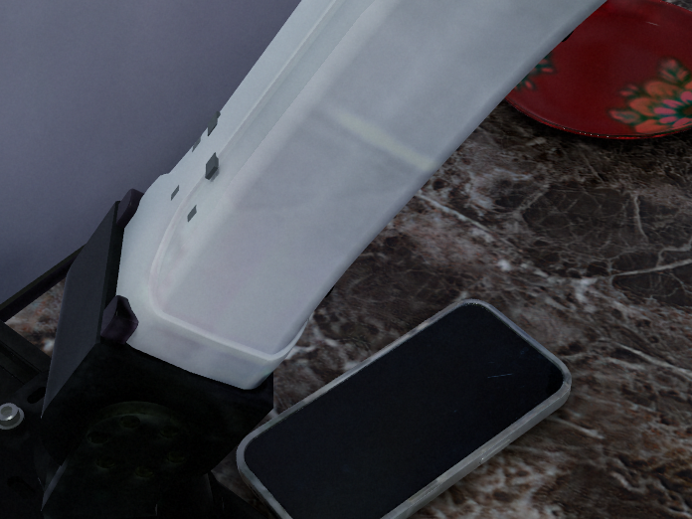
> I'd like the distance from the camera to the point at (400, 330). Report lengths in inches.
22.0 inches.
> How far does the black phone near (390, 422) lie from the point of view of this shot? Report lengths in inches.
19.8 inches.
> What's the distance between the point at (400, 330) and the black phone near (390, 422)? Report lengths in inches.
2.7 inches.
> How much distance separates the camera from the point at (395, 382)? Report lengths in inches.
20.4 inches.
> How far back is the point at (453, 249) relative to the point at (171, 308), as seen by the camera? Report lengths in inches.
10.7 inches.
